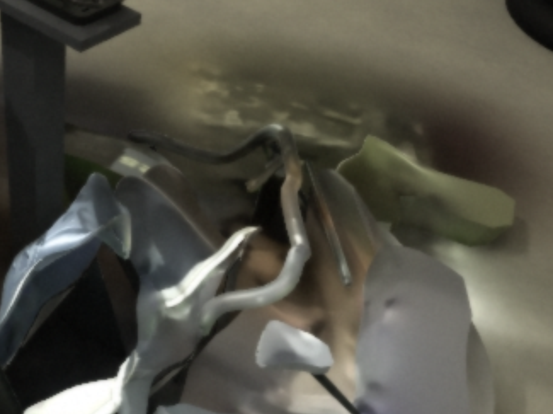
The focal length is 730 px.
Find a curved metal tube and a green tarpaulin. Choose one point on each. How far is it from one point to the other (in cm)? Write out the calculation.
Curved metal tube: pixel (273, 193), depth ≈ 113.7 cm
Green tarpaulin: pixel (416, 195), depth ≈ 121.3 cm
Difference across the image ≈ 24.7 cm
Depth difference = 121.3 - 113.7 = 7.6 cm
Straight-line distance = sqrt(difference across the image^2 + depth difference^2) = sqrt(24.7^2 + 7.6^2) = 25.8 cm
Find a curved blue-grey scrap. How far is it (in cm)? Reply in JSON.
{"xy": [82, 225], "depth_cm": 81.2}
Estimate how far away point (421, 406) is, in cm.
81.3
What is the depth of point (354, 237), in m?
1.093
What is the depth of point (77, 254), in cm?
89.9
